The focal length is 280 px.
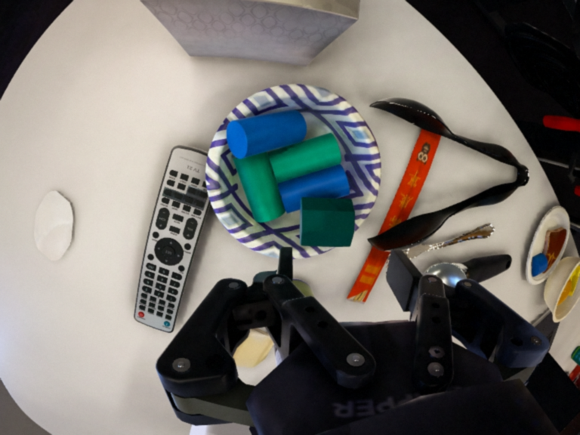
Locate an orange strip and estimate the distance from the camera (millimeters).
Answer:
[426,152], 272 millimeters

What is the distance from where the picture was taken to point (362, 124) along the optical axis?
0.727 feet

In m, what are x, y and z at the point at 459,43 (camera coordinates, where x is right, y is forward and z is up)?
(0.762, 0.930, 0.782)

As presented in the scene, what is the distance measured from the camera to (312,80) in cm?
24.0

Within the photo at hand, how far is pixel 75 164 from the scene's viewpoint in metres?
0.228

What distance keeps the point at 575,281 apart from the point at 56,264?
908 mm

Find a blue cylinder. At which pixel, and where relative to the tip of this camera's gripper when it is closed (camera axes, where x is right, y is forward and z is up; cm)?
(291, 121), offset (-3.0, 4.1, 10.0)

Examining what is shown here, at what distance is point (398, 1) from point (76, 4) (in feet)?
1.126

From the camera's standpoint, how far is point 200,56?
21.6 centimetres

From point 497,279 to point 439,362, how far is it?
0.418m

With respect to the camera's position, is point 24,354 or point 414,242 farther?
point 24,354

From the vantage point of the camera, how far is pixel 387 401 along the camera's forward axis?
0.060m

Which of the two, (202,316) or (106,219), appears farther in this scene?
(106,219)

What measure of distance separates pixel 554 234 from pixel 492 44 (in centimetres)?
118.9

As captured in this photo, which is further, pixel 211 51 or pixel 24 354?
pixel 24 354

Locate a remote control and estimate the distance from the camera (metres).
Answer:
(184, 223), 0.244 metres

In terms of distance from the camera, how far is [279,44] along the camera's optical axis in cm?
17.5

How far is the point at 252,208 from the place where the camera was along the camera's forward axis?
239mm

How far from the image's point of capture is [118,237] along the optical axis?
25.9 cm

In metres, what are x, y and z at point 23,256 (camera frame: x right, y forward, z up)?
(-0.344, 0.245, -0.050)

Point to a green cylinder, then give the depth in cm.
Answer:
(290, 157), 22.9 cm
